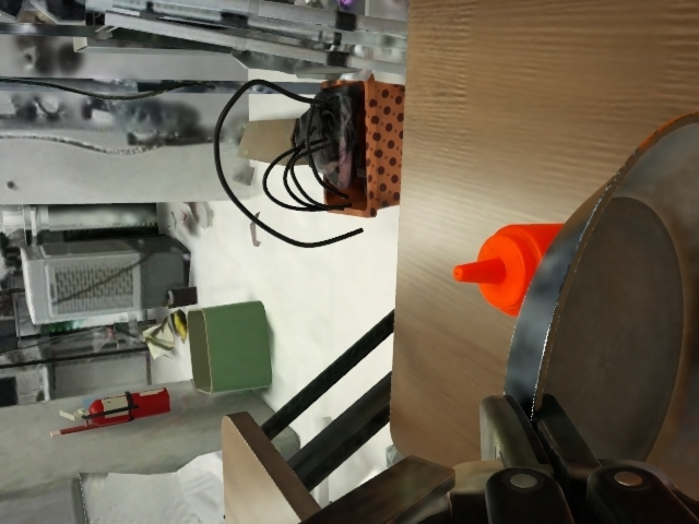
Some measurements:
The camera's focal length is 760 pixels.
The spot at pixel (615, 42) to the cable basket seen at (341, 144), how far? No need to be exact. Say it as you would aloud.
One hundred thirty-two centimetres.
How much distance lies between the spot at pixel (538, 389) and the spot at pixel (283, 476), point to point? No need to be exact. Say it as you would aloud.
Thirty centimetres.
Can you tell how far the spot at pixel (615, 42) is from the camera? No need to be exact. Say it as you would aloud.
Thirty-four centimetres.
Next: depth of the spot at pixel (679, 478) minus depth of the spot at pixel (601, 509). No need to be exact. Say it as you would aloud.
Twelve centimetres.
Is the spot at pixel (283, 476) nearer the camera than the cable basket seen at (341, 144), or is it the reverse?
The spot at pixel (283, 476).
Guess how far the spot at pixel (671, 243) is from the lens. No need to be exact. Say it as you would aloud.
Twenty-three centimetres.
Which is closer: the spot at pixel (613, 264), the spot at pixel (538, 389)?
The spot at pixel (538, 389).
